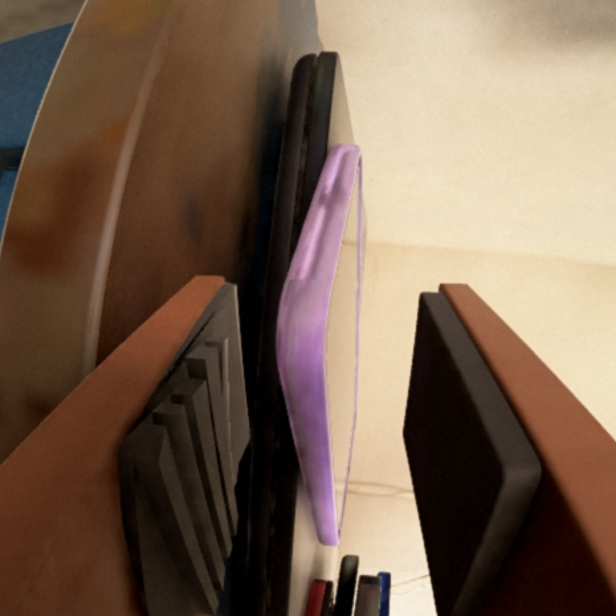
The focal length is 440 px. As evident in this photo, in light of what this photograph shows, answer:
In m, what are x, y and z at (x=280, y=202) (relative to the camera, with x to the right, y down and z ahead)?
(-0.008, -0.030, 0.123)

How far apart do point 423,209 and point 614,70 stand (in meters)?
0.375

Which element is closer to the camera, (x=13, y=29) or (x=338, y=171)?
(x=338, y=171)

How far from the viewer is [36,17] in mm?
207

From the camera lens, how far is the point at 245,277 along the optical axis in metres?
0.118

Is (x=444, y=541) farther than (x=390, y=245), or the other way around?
(x=390, y=245)

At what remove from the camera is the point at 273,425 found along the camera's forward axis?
0.119 metres

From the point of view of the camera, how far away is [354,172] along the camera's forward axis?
0.360 ft

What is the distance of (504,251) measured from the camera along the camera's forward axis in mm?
764

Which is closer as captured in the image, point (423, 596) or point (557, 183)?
point (557, 183)

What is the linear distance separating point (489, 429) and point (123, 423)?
2.8 centimetres

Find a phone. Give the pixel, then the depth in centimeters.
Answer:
(325, 410), 9.0 centimeters

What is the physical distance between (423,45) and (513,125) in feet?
0.409

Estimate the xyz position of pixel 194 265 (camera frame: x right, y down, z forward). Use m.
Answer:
(-0.022, -0.008, 0.084)

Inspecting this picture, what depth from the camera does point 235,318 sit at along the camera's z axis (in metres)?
0.058

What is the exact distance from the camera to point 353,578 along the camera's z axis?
197 millimetres

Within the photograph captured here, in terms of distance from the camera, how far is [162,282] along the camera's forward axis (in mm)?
72

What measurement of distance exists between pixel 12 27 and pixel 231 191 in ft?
0.900
